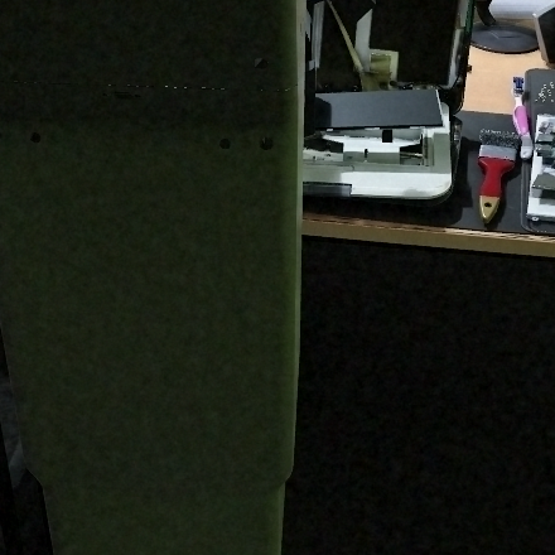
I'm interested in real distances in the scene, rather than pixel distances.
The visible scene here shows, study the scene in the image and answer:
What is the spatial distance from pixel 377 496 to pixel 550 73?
734 mm

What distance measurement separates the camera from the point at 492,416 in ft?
6.601

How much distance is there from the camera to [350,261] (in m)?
2.451

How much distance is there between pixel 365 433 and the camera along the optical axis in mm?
1973

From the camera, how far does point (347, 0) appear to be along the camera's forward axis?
1.107 metres

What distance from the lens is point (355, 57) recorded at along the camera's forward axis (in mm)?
1283

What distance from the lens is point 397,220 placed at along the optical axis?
1136 mm

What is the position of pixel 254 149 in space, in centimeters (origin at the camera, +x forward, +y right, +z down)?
(66.3, -1.2, -7.0)

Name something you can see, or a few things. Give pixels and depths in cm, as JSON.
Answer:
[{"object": "flat rectangular plate", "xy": [411, 107], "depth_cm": 119.2}, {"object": "red handled paint brush", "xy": [492, 160], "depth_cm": 121.8}]

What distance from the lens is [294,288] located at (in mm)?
717

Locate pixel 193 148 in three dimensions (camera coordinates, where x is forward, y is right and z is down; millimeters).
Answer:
(665, -46, -71)

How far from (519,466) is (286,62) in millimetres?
1424

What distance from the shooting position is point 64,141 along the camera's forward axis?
0.667 meters
